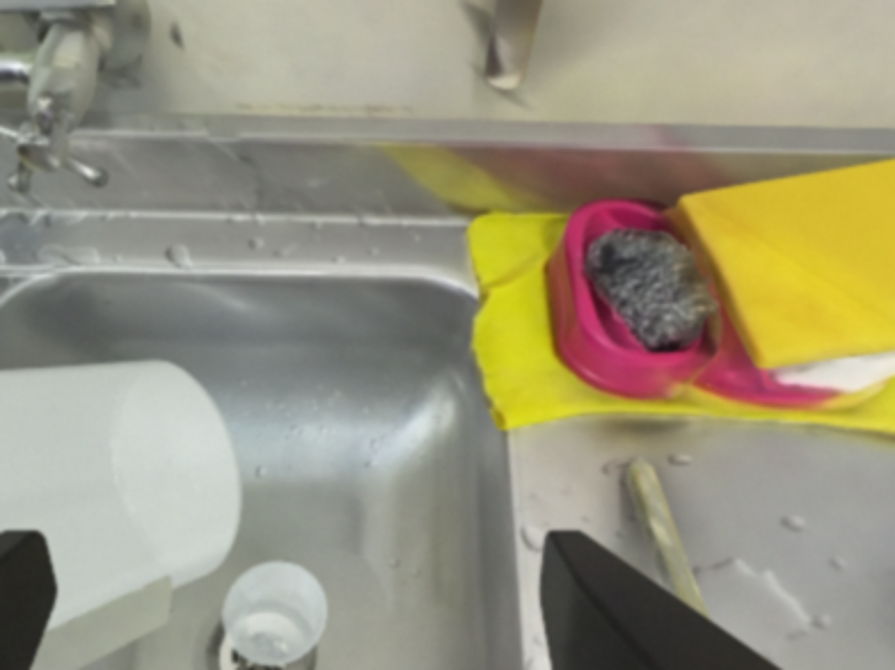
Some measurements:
Measured from the camera, the yellow sponge at (779, 270) is 0.391 m away.
Relative to the gripper, the grey steel wool scourer at (639, 270) is on the right.
The approach-axis offset between the TCP and the surface at (94, 213) is 0.409 m.
